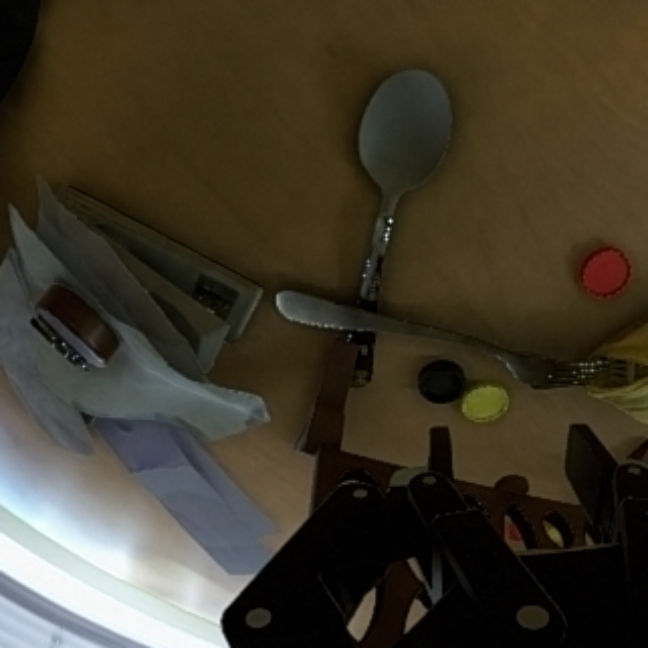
Camera distance of the spoon at (x=412, y=132)? In meters, please.
0.203 metres
How far does the camera sit from the pale lavender paper at (x=168, y=467)? In meters, please.
0.357 metres
dist the spoon at (x=412, y=132) to the crumpled white paper at (x=132, y=386)? In meters, please.
0.210 metres
how far away is the black disc at (x=445, y=372) from the pale lavender paper at (x=168, y=467)
In meters, please.
0.240 metres
Say the depth of the crumpled white paper at (x=132, y=386). In meters, please.
0.264 metres
